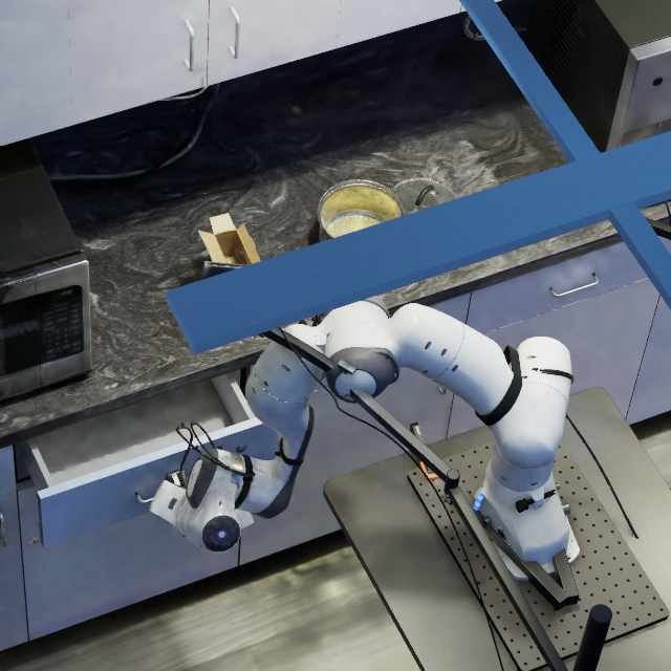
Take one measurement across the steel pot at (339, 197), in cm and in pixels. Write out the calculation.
Actual span ≈ 16.7 cm
Edge pixels: (316, 216), (394, 191)
Apparent span = √((394 − 316)² + (216 − 191)²) = 82 px
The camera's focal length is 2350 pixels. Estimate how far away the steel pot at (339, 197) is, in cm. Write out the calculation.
Depth = focal length × actual span / apparent span = 2350 × 16.7 / 82 = 478.6 cm
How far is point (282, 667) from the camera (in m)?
5.098
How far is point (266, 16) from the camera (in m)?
4.242
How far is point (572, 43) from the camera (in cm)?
472.9
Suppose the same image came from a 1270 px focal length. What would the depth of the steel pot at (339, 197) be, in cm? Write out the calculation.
Depth = focal length × actual span / apparent span = 1270 × 16.7 / 82 = 258.6 cm
